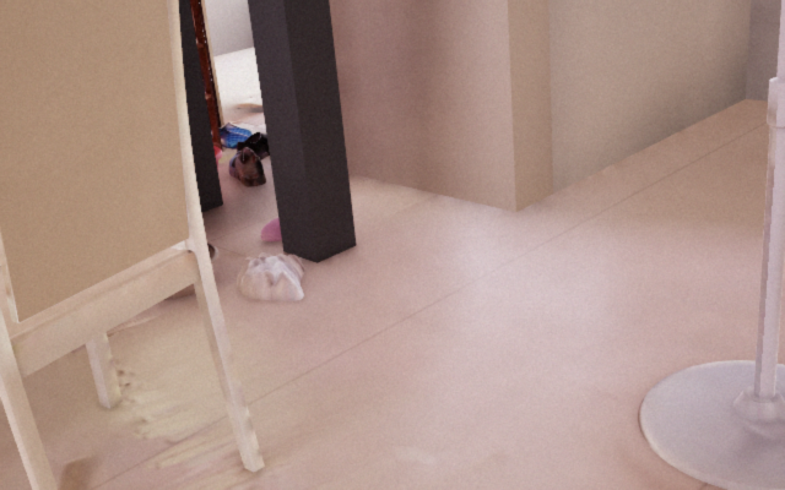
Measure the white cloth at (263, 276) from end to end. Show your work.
Physical size ≈ 15.8 cm
Opposite edges: (238, 275), (301, 278)
Apparent size = √((301 - 238)² + (278 - 275)²) = 63 px
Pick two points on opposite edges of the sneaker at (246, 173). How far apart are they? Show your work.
Physical size ≈ 12.9 cm
Opposite edges: (241, 150), (250, 187)
Apparent size = √((250 - 241)² + (187 - 150)²) = 38 px
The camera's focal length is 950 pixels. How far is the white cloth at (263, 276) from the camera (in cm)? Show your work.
Distance = focal length × physical size / apparent size = 950 × 15.8 / 63 = 238.3 cm
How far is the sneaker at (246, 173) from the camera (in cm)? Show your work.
Distance = focal length × physical size / apparent size = 950 × 12.9 / 38 = 322.5 cm
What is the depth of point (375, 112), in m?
2.959
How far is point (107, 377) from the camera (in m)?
1.857
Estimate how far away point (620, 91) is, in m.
2.936
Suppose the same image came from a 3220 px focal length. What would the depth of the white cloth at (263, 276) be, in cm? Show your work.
Distance = focal length × physical size / apparent size = 3220 × 15.8 / 63 = 807.6 cm
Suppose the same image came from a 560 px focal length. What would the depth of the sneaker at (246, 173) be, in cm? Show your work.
Distance = focal length × physical size / apparent size = 560 × 12.9 / 38 = 190.1 cm
